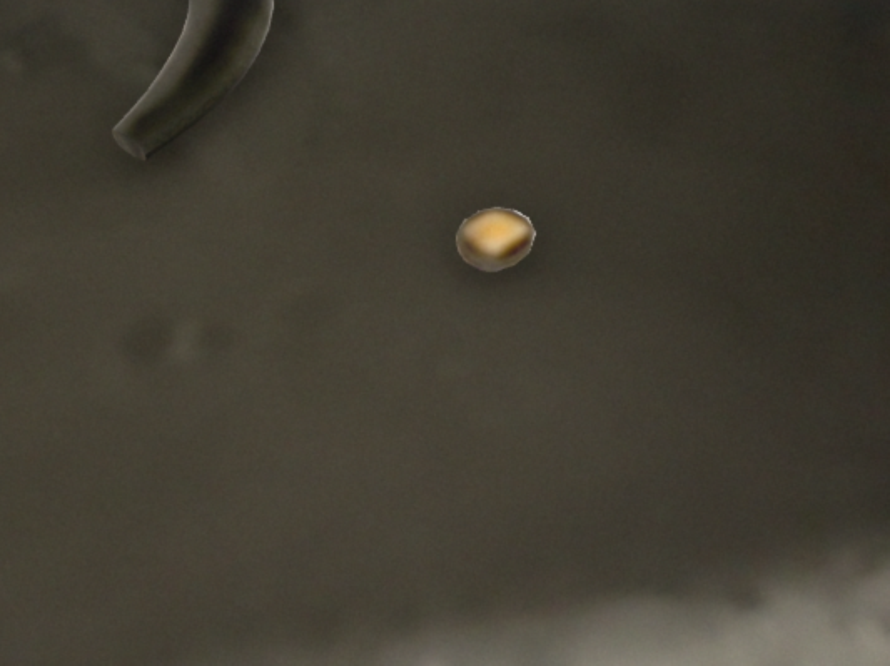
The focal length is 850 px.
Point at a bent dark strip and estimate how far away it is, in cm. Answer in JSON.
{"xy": [202, 80], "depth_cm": 17.0}
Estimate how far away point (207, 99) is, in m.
0.17
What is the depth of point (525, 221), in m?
0.14
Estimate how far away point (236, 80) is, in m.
0.17
